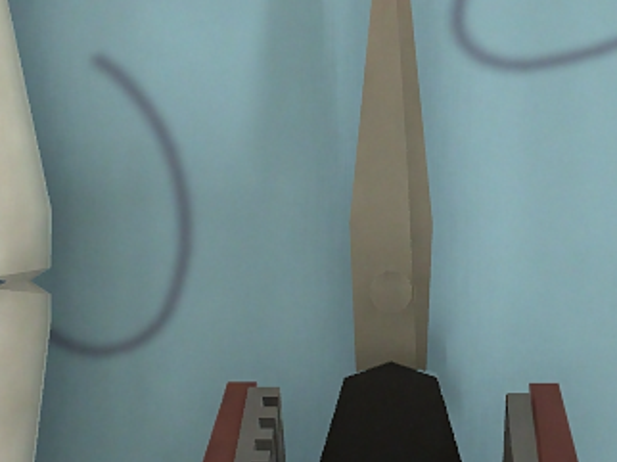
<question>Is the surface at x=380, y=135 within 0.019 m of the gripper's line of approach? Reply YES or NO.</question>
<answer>NO</answer>
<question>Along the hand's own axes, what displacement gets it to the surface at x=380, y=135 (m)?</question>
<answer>left 0.002 m, up 0.034 m and forward 0.022 m</answer>
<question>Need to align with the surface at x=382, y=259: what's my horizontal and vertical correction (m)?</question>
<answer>left 0.001 m and up 0.021 m</answer>
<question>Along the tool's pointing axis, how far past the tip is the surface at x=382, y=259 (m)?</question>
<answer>0.012 m</answer>
